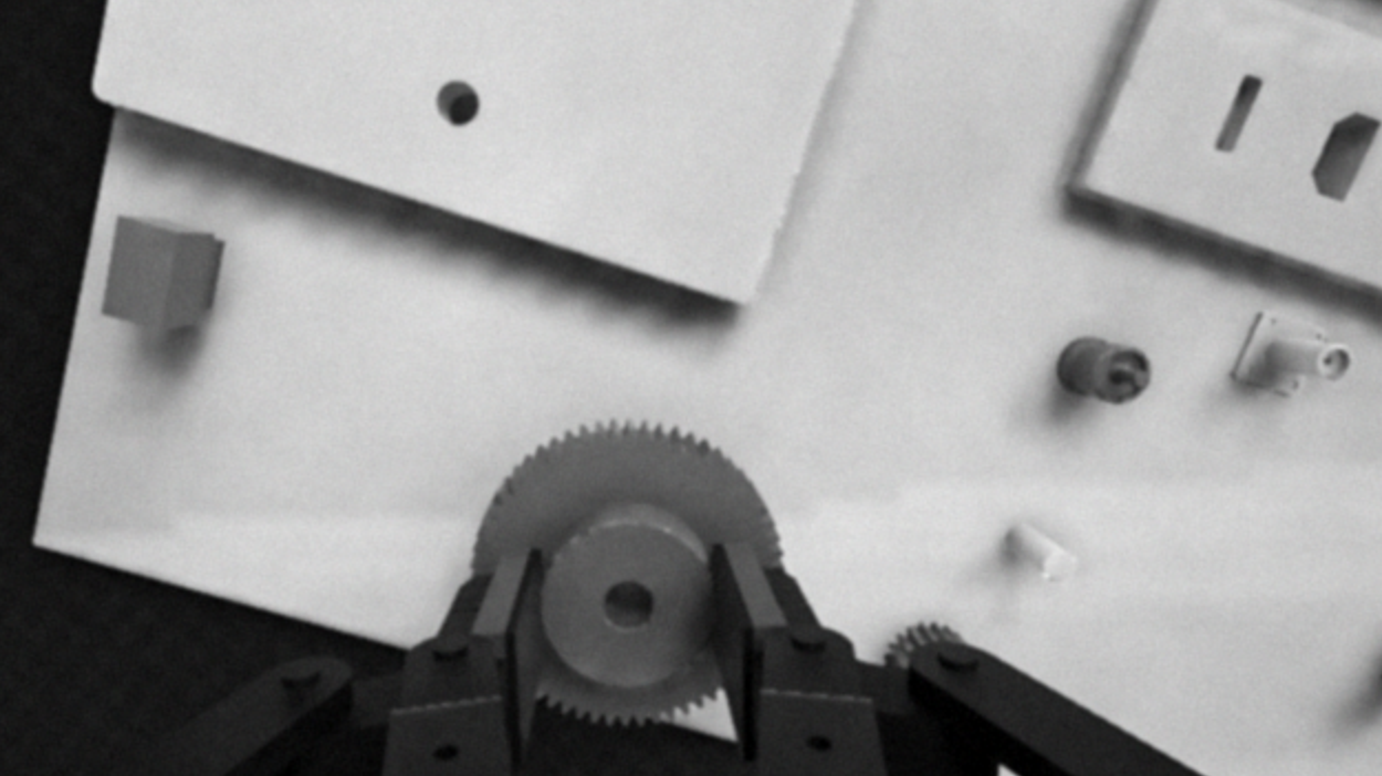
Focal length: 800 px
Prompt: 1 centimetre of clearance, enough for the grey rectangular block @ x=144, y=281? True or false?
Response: false

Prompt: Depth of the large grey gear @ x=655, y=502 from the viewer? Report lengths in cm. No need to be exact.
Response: approximately 16 centimetres

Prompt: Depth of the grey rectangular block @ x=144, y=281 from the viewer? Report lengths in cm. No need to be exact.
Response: approximately 17 centimetres

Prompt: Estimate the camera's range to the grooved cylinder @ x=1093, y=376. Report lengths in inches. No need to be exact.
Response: approximately 7 inches

